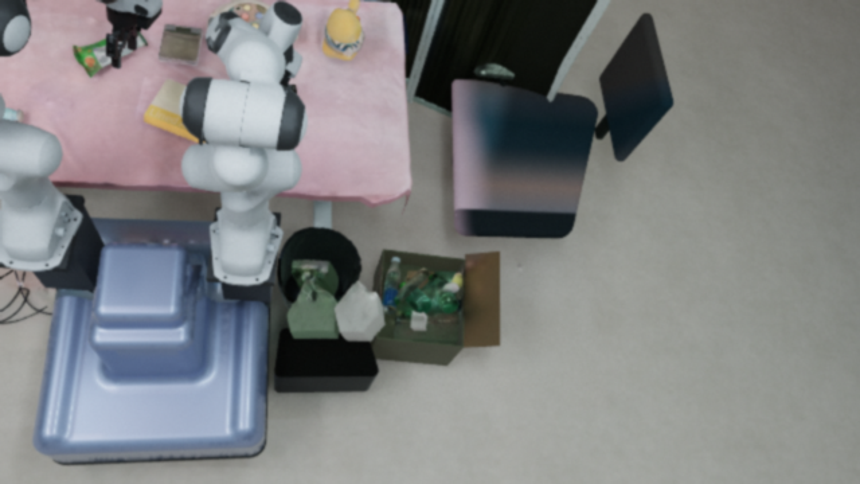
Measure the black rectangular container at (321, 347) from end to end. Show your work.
Physical span ~ 30.5 cm
Edge pixels: (279, 335), (373, 338)
Apparent span = sqrt((373 - 279)**2 + (338 - 335)**2) = 94 px
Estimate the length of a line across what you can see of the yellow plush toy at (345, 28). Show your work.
Physical span ~ 11.6 cm
Edge pixels: (325, 25), (363, 32)
Apparent span = sqrt((363 - 325)**2 + (32 - 25)**2) = 39 px
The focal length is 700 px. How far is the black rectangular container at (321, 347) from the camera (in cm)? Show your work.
Distance from the camera = focal length * physical span / apparent span = 700 * 30.5 / 94 = 227.1 cm
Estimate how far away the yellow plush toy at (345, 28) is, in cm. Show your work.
Distance from the camera = focal length * physical span / apparent span = 700 * 11.6 / 39 = 208.2 cm
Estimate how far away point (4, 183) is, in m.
1.514
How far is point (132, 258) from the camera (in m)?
1.743
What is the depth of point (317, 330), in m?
2.239
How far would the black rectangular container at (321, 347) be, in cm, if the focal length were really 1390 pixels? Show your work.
Distance from the camera = focal length * physical span / apparent span = 1390 * 30.5 / 94 = 451.0 cm
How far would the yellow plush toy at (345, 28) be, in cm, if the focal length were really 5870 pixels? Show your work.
Distance from the camera = focal length * physical span / apparent span = 5870 * 11.6 / 39 = 1745.9 cm
